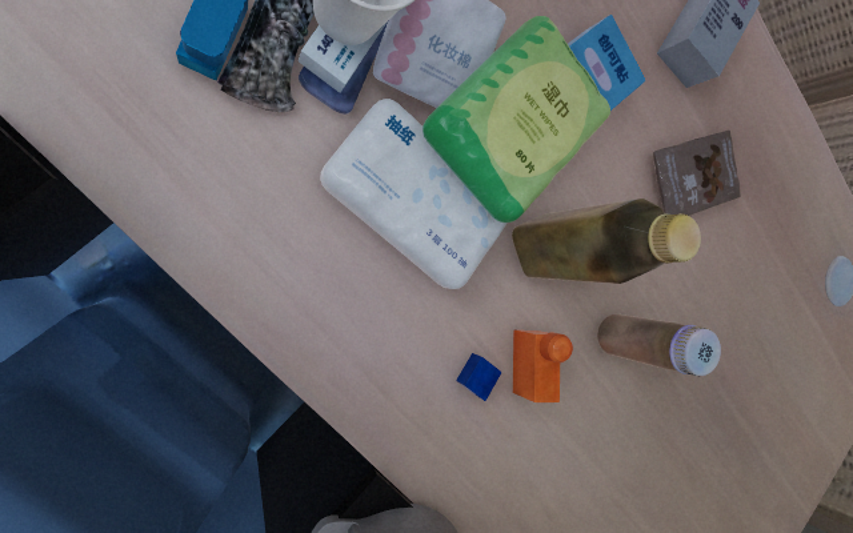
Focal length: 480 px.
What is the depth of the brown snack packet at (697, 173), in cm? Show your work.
Physical size ≈ 7.9 cm
Endpoints: (689, 141), (706, 208)
Size in pixels = √((706 − 689)² + (208 − 141)²) = 69 px
Distance from the camera = focal length × physical size / size in pixels = 480 × 7.9 / 69 = 55.0 cm
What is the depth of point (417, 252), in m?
0.39
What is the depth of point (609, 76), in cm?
45.9
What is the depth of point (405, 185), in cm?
38.6
